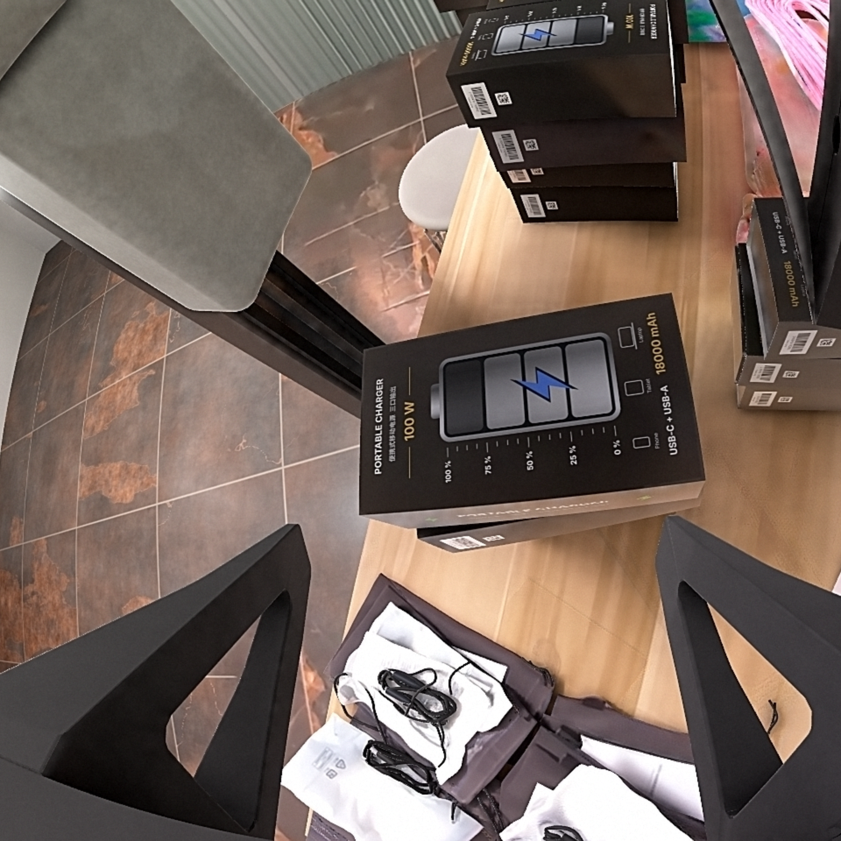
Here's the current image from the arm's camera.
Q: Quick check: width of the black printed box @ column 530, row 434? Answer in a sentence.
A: The width across the black printed box @ column 530, row 434 works out to 109 mm.
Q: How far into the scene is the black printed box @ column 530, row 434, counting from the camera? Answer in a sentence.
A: The black printed box @ column 530, row 434 has a depth from the camera of 270 mm.
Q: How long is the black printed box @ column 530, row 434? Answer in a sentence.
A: Measured along its longest side, the black printed box @ column 530, row 434 is about 179 mm.
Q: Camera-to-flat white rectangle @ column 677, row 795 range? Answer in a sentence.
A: The depth of the flat white rectangle @ column 677, row 795 is 364 mm.
